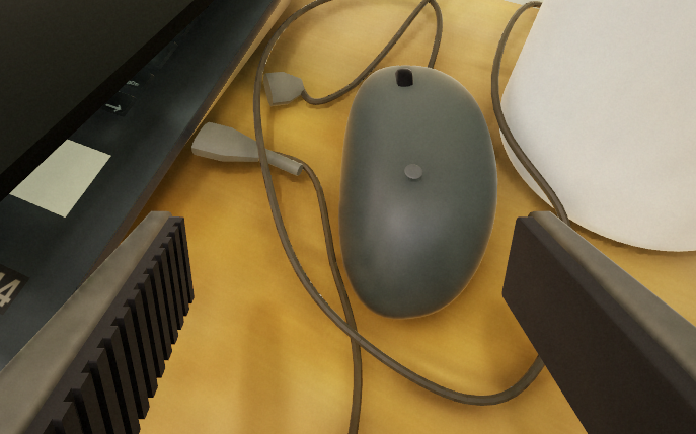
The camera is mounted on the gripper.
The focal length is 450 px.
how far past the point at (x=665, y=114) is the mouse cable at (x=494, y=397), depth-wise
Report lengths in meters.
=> 0.020
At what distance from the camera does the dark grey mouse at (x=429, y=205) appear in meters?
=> 0.148
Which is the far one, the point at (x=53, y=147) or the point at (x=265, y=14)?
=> point at (x=265, y=14)
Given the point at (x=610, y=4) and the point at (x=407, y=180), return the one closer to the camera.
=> point at (x=610, y=4)
